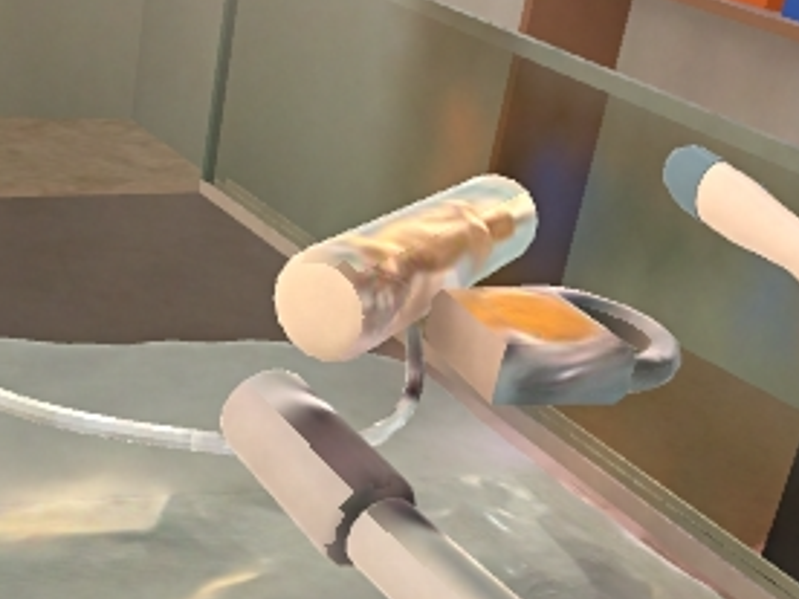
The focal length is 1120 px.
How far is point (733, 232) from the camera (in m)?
0.230
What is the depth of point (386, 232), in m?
0.147
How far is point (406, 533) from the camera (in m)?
0.097
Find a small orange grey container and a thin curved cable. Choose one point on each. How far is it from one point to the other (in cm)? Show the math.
Small orange grey container: at (565, 351), depth ~ 13.9 cm
Thin curved cable: at (50, 415), depth ~ 11.2 cm
Gap in the image plane ~ 5.2 cm
Depth gap = 13.9 - 11.2 = 2.7 cm
Straight-line distance = sqrt(gap in the image plane**2 + depth gap**2) = sqrt(5.2**2 + 2.7**2) = 5.9 cm
